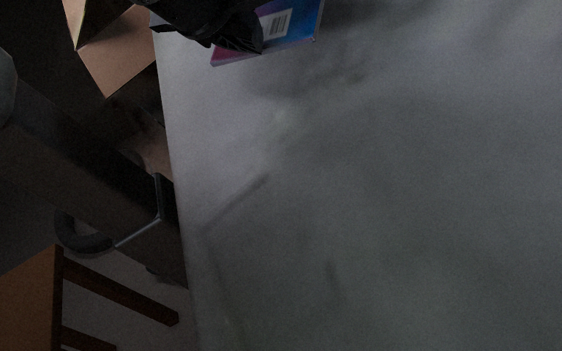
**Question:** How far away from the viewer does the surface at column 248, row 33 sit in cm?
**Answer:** approximately 56 centimeters

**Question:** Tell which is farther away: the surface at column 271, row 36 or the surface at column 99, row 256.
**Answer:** the surface at column 99, row 256

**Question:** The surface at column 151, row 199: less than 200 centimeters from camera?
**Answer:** yes

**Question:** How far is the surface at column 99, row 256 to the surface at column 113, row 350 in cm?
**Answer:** approximately 40 centimeters

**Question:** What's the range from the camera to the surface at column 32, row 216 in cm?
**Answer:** approximately 231 centimeters

